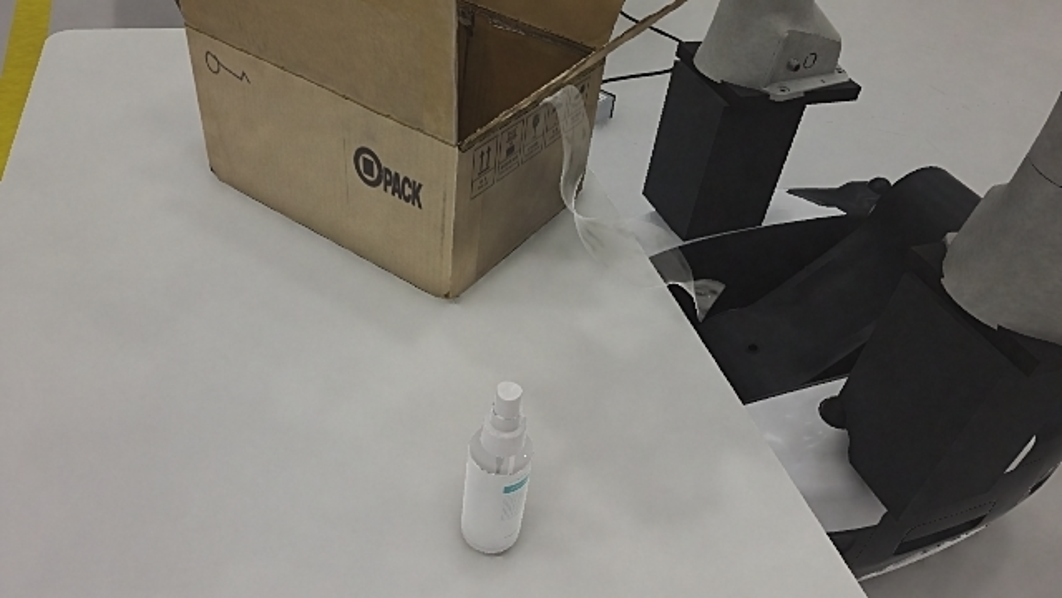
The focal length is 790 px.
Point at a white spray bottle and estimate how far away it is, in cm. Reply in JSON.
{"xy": [483, 485], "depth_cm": 47.5}
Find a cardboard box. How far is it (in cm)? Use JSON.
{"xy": [311, 97], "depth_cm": 65.9}
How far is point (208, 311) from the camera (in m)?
0.660
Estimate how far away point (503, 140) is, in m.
0.652
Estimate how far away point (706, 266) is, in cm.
123.0
